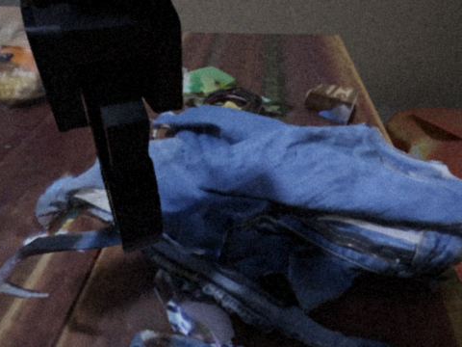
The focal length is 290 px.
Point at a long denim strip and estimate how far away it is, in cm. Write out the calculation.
Position in the image: (170, 258)
Endpoints: (254, 326), (269, 294)
Apparent size = sqrt((269 - 254)^2 + (326 - 294)^2) = 35 px
Physical size: about 3.0 cm
Distance from the camera = focal length * physical size / apparent size = 290 * 3.0 / 35 = 24.9 cm
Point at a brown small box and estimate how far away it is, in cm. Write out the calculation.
Position in the image: (331, 96)
Endpoints: (307, 91), (353, 108)
Apparent size = sqrt((353 - 307)^2 + (108 - 91)^2) = 49 px
Physical size: about 7.9 cm
Distance from the camera = focal length * physical size / apparent size = 290 * 7.9 / 49 = 46.8 cm
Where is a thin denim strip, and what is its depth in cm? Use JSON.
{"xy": [42, 243], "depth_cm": 22.0}
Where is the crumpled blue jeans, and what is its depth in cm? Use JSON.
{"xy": [306, 238], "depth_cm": 28.6}
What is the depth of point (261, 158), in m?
0.315
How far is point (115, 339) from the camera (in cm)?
25.7
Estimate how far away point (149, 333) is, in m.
0.254
